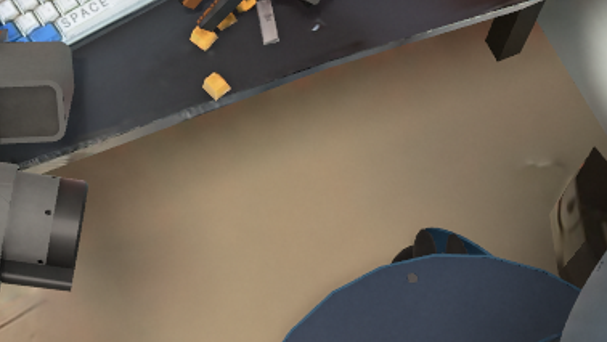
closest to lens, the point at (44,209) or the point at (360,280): the point at (44,209)
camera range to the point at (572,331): 62cm
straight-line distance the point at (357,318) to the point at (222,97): 46cm
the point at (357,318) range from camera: 138cm
